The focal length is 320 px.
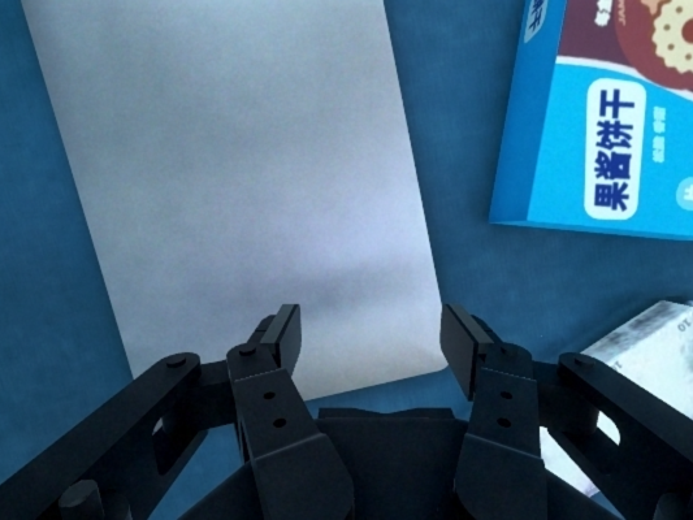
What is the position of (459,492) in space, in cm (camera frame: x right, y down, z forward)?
(1.6, 3.3, 4.5)

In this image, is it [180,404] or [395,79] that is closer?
[180,404]

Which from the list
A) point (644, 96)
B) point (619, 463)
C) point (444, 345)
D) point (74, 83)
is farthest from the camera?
point (74, 83)

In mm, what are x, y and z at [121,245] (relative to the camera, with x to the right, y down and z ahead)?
(-143, -9, 209)

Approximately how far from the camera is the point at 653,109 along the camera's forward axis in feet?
0.564

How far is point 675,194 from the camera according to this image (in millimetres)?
176

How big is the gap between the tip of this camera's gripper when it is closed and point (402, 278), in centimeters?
7.8

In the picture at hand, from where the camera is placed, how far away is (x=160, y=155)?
0.204 m

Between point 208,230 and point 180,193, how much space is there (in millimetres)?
29

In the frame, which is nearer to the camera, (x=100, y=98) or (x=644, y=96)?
(x=644, y=96)

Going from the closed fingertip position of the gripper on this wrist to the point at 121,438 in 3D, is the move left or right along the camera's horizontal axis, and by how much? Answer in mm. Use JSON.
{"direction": "left", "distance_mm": 56}

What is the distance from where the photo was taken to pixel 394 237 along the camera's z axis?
8.28 inches

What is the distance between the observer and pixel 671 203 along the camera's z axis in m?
0.177

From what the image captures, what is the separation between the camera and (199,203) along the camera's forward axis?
0.679 ft

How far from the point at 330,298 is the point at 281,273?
3.6 cm

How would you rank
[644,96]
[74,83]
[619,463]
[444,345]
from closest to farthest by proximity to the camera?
[619,463], [444,345], [644,96], [74,83]

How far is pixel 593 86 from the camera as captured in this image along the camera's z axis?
0.560ft

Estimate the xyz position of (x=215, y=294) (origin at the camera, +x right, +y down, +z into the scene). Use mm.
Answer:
(-86, 23, 212)

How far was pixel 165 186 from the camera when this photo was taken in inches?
8.10

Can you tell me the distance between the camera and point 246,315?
0.702ft

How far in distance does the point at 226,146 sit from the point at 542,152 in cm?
18.5

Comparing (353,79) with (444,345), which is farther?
(353,79)

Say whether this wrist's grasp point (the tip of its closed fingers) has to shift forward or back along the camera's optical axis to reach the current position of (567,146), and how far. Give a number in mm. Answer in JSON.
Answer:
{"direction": "forward", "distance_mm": 32}

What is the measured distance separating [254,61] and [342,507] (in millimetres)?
227

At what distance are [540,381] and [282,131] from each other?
18.7 cm

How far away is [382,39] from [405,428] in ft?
0.713

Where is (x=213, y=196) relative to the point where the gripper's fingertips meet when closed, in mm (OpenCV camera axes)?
(-95, -69, 65)
